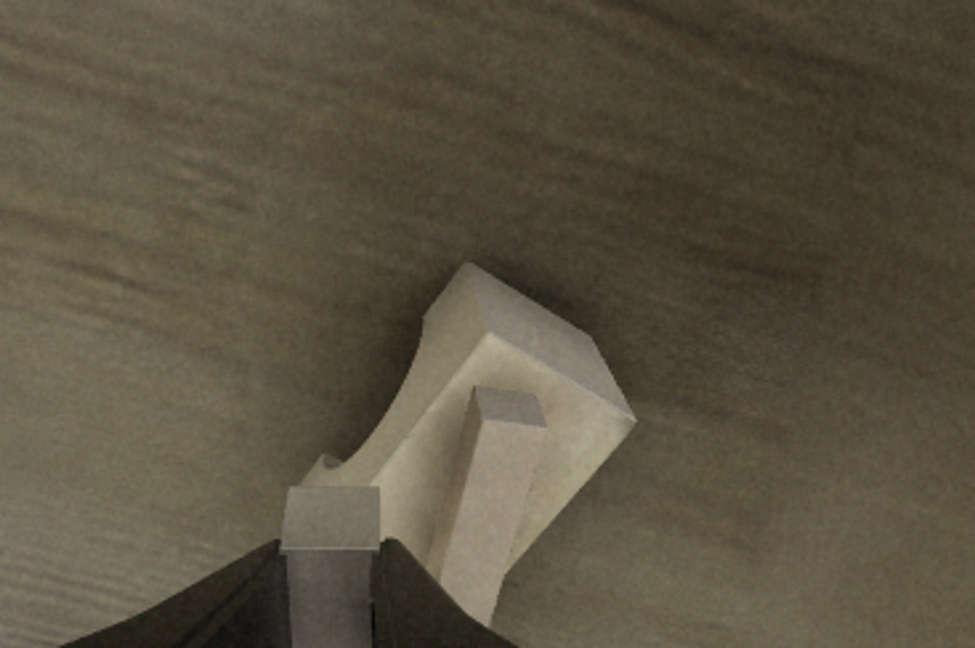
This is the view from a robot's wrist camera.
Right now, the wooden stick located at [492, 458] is 3.3 centimetres from the gripper tips.
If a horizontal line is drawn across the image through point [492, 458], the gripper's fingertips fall below it.
